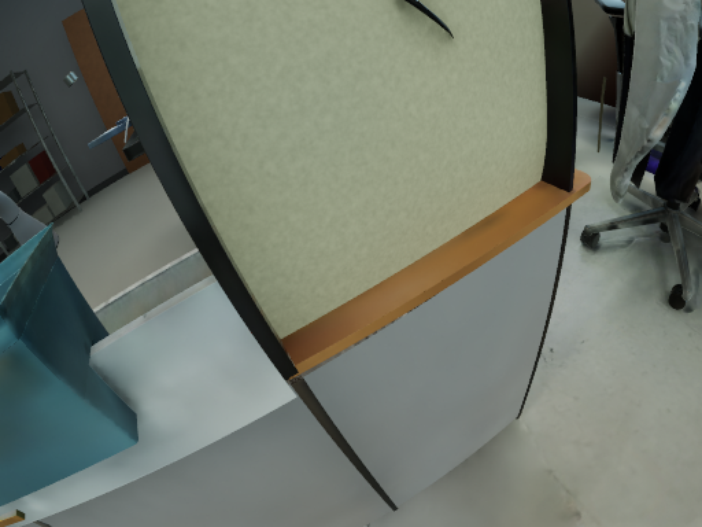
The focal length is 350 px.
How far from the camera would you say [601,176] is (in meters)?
1.292

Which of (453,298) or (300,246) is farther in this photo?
(453,298)

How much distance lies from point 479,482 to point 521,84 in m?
0.709

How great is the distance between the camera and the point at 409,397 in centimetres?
35.5

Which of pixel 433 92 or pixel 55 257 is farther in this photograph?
pixel 433 92

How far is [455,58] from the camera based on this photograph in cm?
22.1

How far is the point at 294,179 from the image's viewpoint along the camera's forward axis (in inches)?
8.43

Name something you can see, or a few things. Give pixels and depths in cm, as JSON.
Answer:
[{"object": "office chair", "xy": [672, 223], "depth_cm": 80.4}]

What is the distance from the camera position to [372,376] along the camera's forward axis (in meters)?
0.301

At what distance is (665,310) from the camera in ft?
2.409

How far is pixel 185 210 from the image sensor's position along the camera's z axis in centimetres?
15.5

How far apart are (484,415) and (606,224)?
820 millimetres

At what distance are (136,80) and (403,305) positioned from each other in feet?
0.768

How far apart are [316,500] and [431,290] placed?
0.328 metres

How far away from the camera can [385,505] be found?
54.8 cm

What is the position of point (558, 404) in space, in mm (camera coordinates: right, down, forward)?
(480, 325, 675)

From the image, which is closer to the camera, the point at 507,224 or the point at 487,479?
the point at 507,224

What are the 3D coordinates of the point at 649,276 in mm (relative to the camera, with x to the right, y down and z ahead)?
(944, 41, 839)
